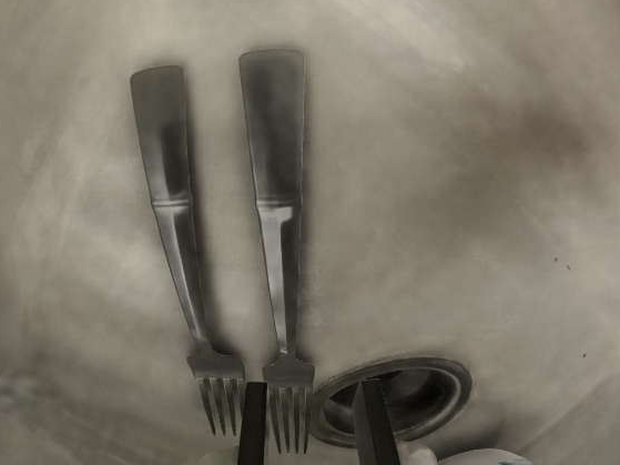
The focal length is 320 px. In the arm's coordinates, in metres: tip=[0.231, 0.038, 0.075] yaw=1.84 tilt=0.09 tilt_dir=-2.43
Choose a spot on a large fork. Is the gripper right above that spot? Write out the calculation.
Large fork: at (277, 164)
Where the gripper would land: (310, 326)
Offset right in the picture ≈ -0.014 m
Offset up in the picture ≈ 0.074 m
Picture right, in the arm's axes = (cos(yaw), sin(yaw)) = (cos(1.84), sin(1.84)) = (-0.266, 0.964)
Picture up, in the arm's axes = (-sin(yaw), cos(yaw)) = (-0.964, -0.266)
Move = offset right × picture right + offset up × picture up = -0.014 × (-0.266, 0.964) + 0.074 × (-0.964, -0.266) = (-0.068, -0.033) m
New position = tip + move = (0.231, 0.038) + (-0.068, -0.033) = (0.163, 0.005) m
Distance to move = √((-0.068)² + (-0.033)²) = 0.076 m
Lined up (within 0.02 m)? 0.076 ≥ 0.02, so no
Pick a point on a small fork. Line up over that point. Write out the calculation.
Small fork: at (169, 142)
Where the gripper would land: (310, 326)
Offset right in the picture ≈ -0.050 m
Offset up in the picture ≈ 0.083 m
Picture right, in the arm's axes = (cos(yaw), sin(yaw)) = (cos(1.84), sin(1.84)) = (-0.266, 0.964)
Picture up, in the arm's axes = (-sin(yaw), cos(yaw)) = (-0.964, -0.266)
Move = offset right × picture right + offset up × picture up = -0.050 × (-0.266, 0.964) + 0.083 × (-0.964, -0.266) = (-0.067, -0.070) m
New position = tip + move = (0.231, 0.038) + (-0.067, -0.070) = (0.164, -0.032) m
Distance to move = √((-0.067)² + (-0.070)²) = 0.097 m
Lined up to begin with (within 0.02 m)? 0.097 ≥ 0.02, so no
